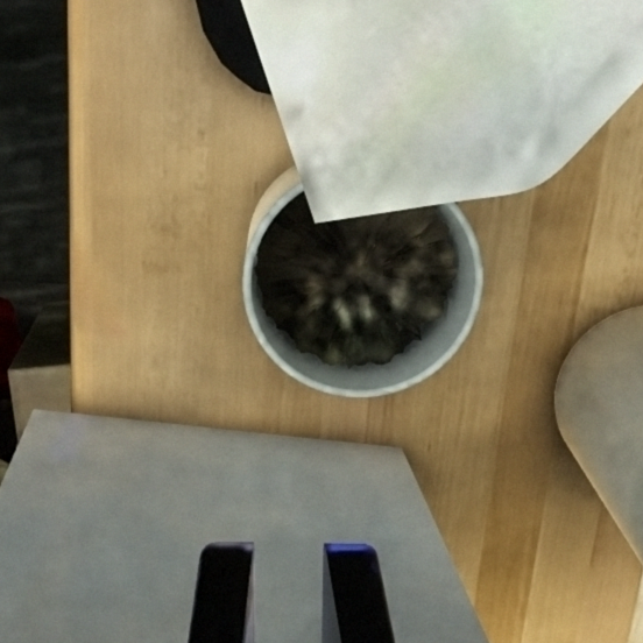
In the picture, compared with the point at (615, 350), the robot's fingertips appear lower.
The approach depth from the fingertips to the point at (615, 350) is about 19.3 cm.
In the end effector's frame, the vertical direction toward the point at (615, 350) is down.
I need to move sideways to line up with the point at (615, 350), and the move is 13.0 cm to the right.
